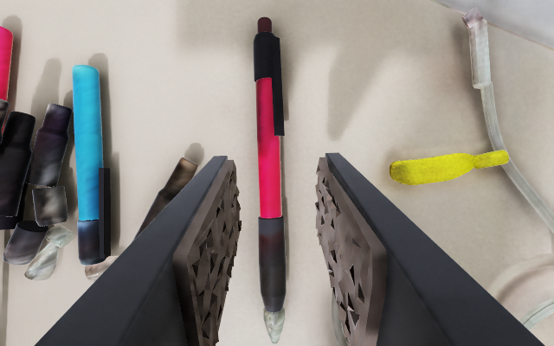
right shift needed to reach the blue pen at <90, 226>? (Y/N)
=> N
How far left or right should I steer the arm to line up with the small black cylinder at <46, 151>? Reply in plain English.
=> The left/right gap between the gripper fingers and the small black cylinder at <46, 151> measures 0.097 m to the left.
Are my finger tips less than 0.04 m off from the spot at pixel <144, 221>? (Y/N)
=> N
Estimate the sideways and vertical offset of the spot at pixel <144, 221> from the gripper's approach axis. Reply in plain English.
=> The in-plane displacement from the gripper axis to the spot at pixel <144, 221> amounts to 0.056 m to the left and 0.024 m down.
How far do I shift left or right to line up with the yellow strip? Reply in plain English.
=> The left-right offset of the yellow strip with respect to the end effector is 0.078 m to the right.
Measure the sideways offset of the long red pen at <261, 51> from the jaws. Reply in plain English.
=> Taken left-right from the claw, the long red pen at <261, 51> is located 0.006 m to the left.
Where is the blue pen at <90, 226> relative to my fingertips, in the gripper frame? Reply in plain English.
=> In the gripper's own frame, the offset from the fingertips to the blue pen at <90, 226> is 0.078 m to the left, 0.025 m down and 0.024 m forward.
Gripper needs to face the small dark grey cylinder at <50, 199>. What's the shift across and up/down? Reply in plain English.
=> Lining up the fingers on the small dark grey cylinder at <50, 199> means moving them 0.096 m to the left and 0.015 m down.
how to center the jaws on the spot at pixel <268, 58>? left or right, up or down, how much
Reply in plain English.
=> The sideways and vertical offset from the gripper's axis to the spot at pixel <268, 58> is 0.003 m to the left and 0.041 m up.
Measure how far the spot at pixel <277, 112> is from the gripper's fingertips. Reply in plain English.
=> Right now, the spot at pixel <277, 112> is 0.043 m from the gripper tips.
